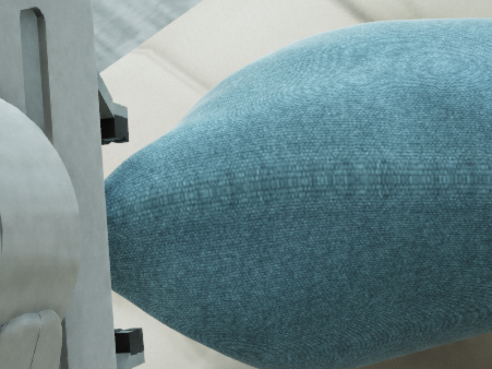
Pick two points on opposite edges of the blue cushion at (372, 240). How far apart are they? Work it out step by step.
Real size ≈ 18.1 cm
Edges: (358, 24), (381, 361)
Apparent size = sqrt((381 - 358)^2 + (361 - 24)^2) = 338 px
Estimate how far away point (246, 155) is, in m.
0.365
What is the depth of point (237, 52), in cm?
88.8
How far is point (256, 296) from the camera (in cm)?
38.9
